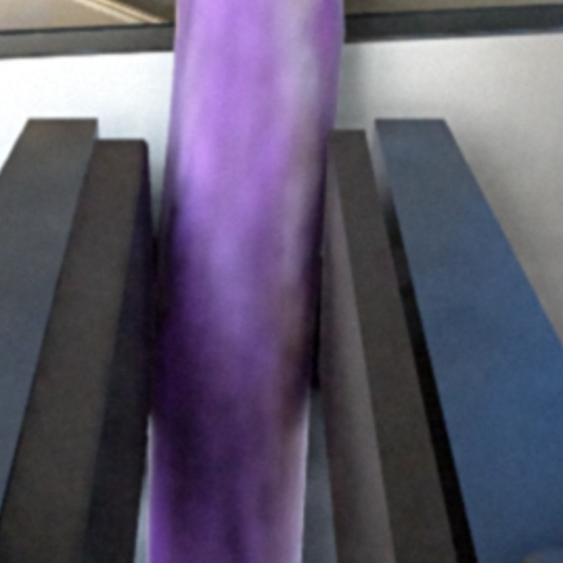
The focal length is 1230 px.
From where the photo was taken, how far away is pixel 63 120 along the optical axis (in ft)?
0.239

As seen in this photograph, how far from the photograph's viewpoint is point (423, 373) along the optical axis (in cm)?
5.3

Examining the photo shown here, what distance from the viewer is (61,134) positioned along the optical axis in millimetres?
71

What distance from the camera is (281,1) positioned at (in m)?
0.069

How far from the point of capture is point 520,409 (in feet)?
0.156

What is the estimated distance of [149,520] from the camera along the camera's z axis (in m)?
0.072

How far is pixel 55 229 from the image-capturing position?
0.198 ft

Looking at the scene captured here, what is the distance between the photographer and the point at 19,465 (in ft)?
0.146
